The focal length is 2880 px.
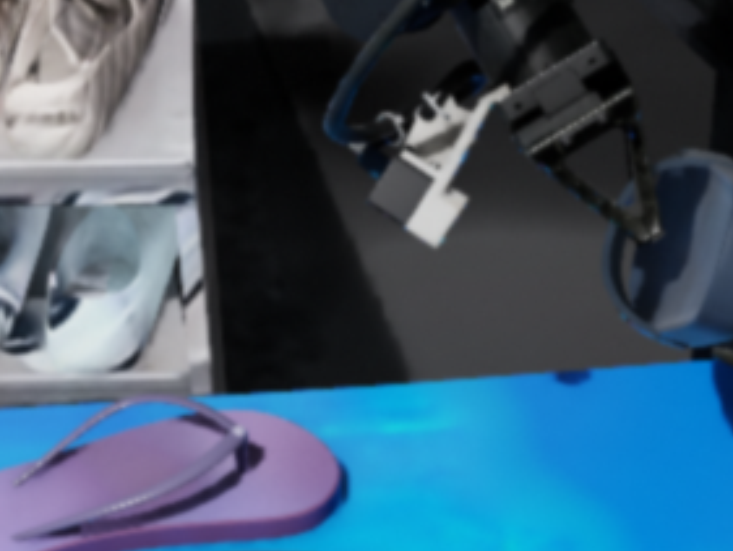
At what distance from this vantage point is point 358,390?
1718 mm

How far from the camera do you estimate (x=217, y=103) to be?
2413 mm

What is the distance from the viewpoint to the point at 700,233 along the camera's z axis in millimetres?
1476

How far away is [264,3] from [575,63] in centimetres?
91.9

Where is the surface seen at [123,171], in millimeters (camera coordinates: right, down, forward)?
(-160, -69, 1899)

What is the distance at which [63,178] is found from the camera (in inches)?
74.90

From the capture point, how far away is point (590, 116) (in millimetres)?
1441

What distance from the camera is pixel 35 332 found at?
2.122 metres

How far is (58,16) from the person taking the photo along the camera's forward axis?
6.718 feet

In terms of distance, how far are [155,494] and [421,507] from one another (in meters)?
0.158

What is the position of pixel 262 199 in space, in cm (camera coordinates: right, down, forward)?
(-9.0, -6.5, 248.8)

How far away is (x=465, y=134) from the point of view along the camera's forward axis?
148.1 centimetres

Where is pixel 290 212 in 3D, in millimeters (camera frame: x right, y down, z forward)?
(-66, -54, 2498)

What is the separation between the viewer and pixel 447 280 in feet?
8.376
